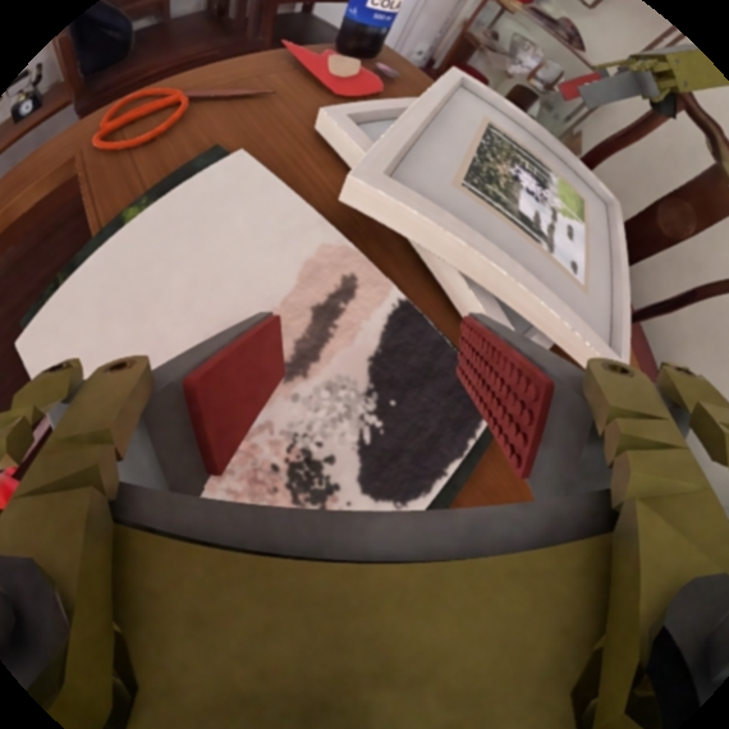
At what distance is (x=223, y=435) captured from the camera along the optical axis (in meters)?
0.060

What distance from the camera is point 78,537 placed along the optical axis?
12 millimetres

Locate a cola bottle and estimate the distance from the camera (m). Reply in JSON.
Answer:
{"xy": [368, 23], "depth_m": 0.221}

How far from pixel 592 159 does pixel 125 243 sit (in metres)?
0.703

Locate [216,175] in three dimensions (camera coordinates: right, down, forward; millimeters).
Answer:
(-99, -128, 175)

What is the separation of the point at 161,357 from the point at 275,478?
3.48 inches

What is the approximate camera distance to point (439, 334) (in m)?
0.196

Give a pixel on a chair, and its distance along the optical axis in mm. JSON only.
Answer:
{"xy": [677, 215], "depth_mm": 351}

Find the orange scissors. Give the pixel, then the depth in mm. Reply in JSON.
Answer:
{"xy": [124, 118], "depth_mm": 172}

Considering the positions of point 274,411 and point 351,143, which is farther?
point 351,143

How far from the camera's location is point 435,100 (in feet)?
0.668

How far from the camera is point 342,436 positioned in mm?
167

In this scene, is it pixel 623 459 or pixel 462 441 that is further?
pixel 462 441

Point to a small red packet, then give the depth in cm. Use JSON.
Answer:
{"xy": [347, 70], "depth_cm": 24.6}

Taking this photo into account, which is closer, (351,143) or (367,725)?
(367,725)

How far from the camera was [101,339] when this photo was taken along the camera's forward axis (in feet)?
0.451

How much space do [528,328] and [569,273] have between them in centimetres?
6.2

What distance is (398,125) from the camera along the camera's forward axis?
0.594 ft

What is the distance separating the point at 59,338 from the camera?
0.128 metres

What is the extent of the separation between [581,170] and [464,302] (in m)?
0.267

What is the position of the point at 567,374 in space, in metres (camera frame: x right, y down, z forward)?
(0.036, 0.001, 0.049)
